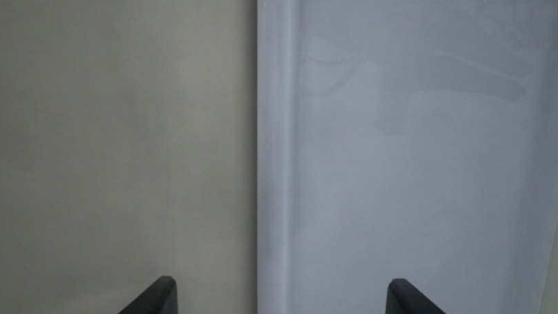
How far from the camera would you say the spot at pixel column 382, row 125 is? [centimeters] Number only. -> 17.8
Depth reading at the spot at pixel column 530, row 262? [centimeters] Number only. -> 25.7
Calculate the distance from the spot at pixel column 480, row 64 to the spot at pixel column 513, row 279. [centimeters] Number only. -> 14.0
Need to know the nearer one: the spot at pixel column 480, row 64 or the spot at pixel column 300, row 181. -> spot at pixel column 300, row 181
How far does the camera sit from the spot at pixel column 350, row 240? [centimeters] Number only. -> 18.6
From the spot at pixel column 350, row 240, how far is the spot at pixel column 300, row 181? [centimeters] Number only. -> 4.1
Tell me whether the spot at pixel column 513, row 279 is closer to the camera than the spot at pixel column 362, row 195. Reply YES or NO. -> NO
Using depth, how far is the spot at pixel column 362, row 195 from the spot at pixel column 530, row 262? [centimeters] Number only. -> 14.2
